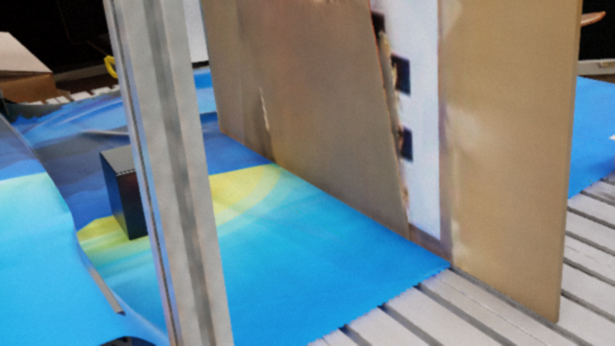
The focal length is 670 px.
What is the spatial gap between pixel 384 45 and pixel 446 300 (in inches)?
8.41

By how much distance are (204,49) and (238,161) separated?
461 mm

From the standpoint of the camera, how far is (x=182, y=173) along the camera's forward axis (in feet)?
1.150

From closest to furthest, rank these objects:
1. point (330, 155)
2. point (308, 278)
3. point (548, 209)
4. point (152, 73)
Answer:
1. point (152, 73)
2. point (548, 209)
3. point (308, 278)
4. point (330, 155)

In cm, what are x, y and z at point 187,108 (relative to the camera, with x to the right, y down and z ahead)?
(-5.9, -3.2, 33.2)

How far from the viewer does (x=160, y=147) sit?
0.331 m

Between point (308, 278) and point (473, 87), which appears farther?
point (308, 278)

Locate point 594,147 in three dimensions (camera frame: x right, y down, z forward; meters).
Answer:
(0.335, -0.030, 0.785)

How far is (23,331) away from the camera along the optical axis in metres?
0.417

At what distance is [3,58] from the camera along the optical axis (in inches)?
62.98

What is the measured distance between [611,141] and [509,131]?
391mm

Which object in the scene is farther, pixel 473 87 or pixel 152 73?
pixel 473 87

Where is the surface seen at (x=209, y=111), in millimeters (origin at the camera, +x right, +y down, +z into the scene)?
(-151, -96, 1041)

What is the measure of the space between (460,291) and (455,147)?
0.116 m

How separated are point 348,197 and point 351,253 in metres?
0.092

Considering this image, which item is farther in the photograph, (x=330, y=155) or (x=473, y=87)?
(x=330, y=155)

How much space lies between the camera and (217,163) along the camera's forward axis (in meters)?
0.833

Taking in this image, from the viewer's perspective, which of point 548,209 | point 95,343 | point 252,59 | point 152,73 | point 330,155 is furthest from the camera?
point 252,59

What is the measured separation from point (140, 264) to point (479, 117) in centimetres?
32.9

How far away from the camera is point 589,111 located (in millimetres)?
899

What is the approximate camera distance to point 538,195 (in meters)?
0.467

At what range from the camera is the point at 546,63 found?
0.430 metres

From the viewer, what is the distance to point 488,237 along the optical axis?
0.524m
